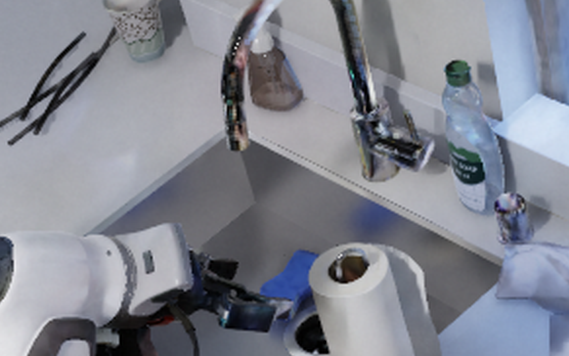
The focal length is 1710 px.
Looking through the camera, the chrome tap spout @ (358, 65) is about 2.3 m away.
The camera sees the clear dish soap bottle @ (464, 124) at a depth of 2.2 m.
Along the camera's viewing axis, the soap dispenser @ (286, 90) is 2.5 m out.
The camera is separated from the spot at (18, 188) by 2.5 m.
In the real scene, the soap dispenser @ (286, 90) and the clear dish soap bottle @ (464, 124) are separated by 0.4 m, point to point.
The spot at (393, 268) lies at roughly 1.8 m from the camera.
